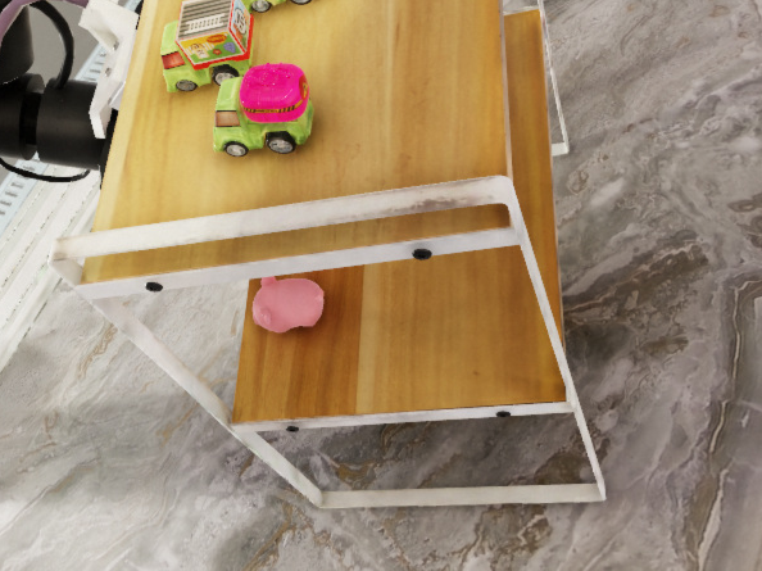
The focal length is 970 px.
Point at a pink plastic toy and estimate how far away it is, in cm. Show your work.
Location: (268, 309)
Edges: (253, 302), (323, 307)
Apparent size = sqrt((323 - 253)**2 + (307 - 302)**2) = 70 px
Actual size ~ 4.3 cm
Depth = focal length * actual size / apparent size = 970 * 4.3 / 70 = 59.6 cm
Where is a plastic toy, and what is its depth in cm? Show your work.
Location: (195, 51)
Edges: (160, 51), (252, 32)
Apparent size = sqrt((252 - 160)**2 + (51 - 32)**2) = 94 px
Actual size ~ 4.5 cm
Depth = focal length * actual size / apparent size = 970 * 4.5 / 94 = 46.4 cm
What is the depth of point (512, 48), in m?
0.667
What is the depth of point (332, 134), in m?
0.443
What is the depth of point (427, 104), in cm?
43.5
